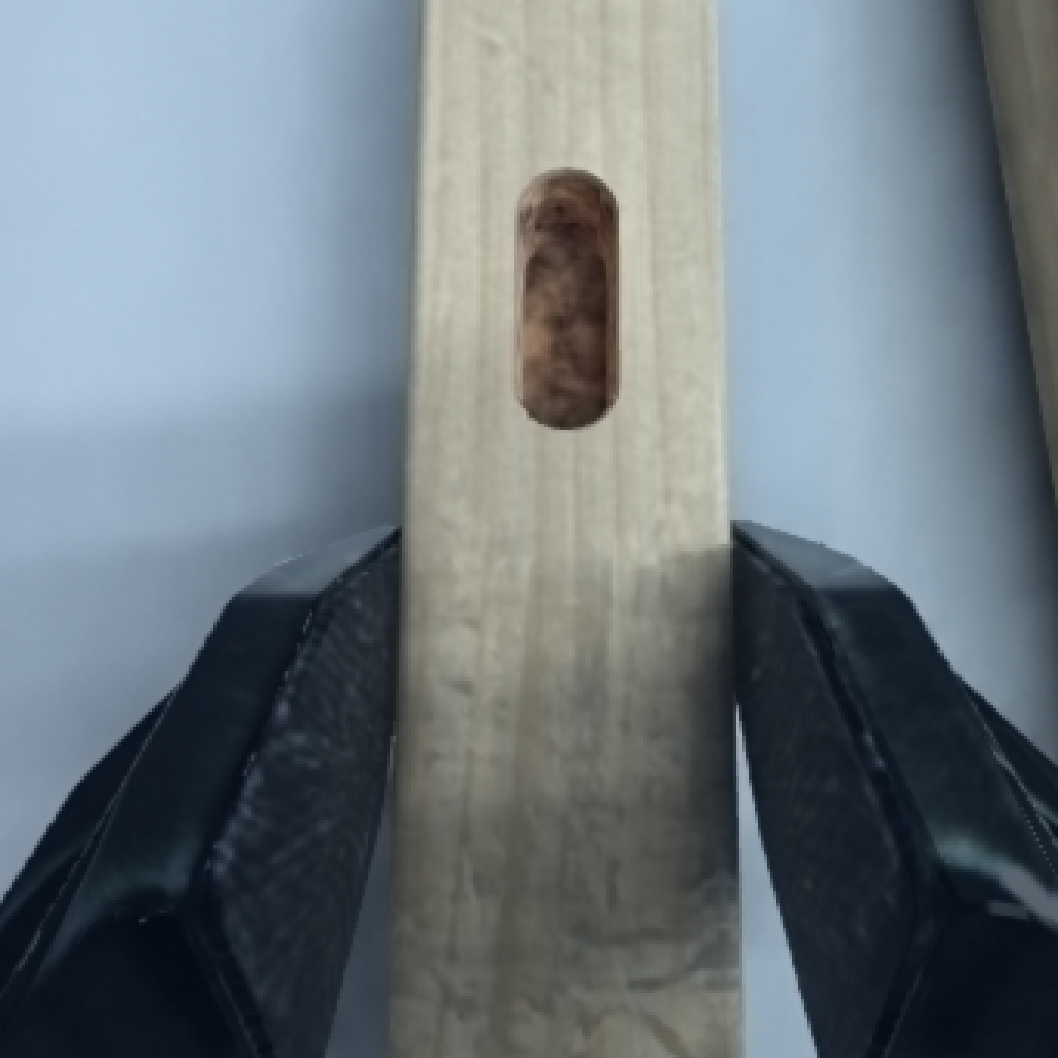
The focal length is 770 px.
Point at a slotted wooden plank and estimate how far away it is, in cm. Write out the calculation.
Pixel: (607, 505)
Endpoints: (402, 491), (730, 491)
Size in the image = 730 - 402 = 328 px
Physical size ≈ 3.4 cm
Distance = focal length * physical size / size in the image = 770 * 3.4 / 328 = 8.0 cm
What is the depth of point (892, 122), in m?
0.130
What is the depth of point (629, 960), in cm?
7.4
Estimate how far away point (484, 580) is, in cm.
7.9
